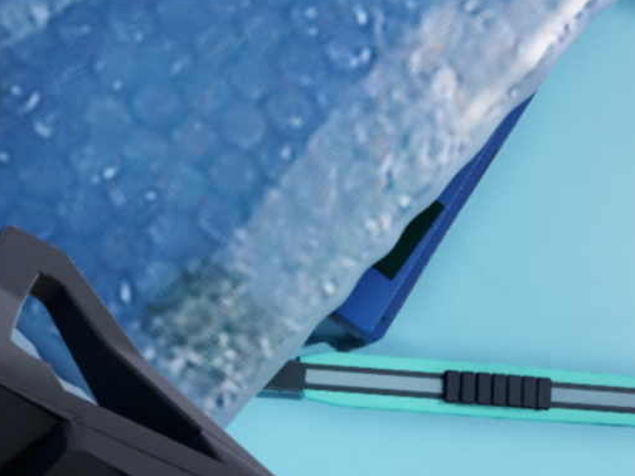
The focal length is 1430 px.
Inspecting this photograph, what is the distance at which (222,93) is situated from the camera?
33.6 centimetres

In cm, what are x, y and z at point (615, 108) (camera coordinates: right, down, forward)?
(8.1, -3.5, 40.1)

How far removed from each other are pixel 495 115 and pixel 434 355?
0.224 ft

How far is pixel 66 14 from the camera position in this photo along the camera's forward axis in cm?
33.0

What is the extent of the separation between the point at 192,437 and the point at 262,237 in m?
0.108

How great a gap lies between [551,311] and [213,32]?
0.121m

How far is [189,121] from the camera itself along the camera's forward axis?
0.333 metres

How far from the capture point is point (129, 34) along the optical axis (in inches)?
13.18

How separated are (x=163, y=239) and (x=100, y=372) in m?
0.083

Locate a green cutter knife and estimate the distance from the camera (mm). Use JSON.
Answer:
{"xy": [546, 393], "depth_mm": 373}

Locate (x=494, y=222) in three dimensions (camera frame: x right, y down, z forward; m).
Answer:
(0.047, -0.004, 0.389)

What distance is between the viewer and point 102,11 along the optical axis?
33.2 cm

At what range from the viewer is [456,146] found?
34.6 centimetres

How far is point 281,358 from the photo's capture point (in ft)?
1.086

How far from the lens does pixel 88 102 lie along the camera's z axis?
33.0 cm
